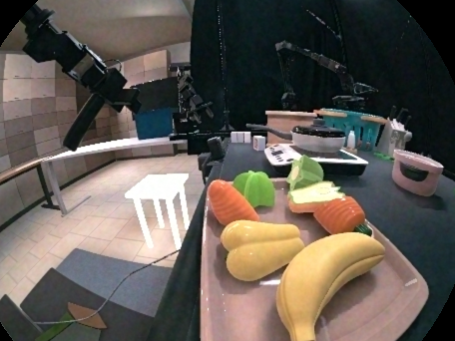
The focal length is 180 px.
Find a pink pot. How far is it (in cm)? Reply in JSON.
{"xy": [413, 175], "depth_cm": 15.7}
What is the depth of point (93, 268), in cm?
93.7
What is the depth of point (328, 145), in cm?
25.8
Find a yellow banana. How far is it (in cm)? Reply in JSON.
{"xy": [300, 278], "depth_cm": 6.4}
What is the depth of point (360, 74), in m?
0.608
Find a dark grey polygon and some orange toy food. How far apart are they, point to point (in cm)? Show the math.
Dark grey polygon: at (88, 338), depth ~ 19.1 cm
Orange toy food: at (232, 202), depth ~ 14.5 cm
Difference in the image plane ~ 40.6 cm
Depth difference = 19.1 - 14.5 = 4.6 cm
Distance = sqrt(difference in the image plane**2 + depth difference**2) = sqrt(40.6**2 + 4.6**2) = 40.9 cm
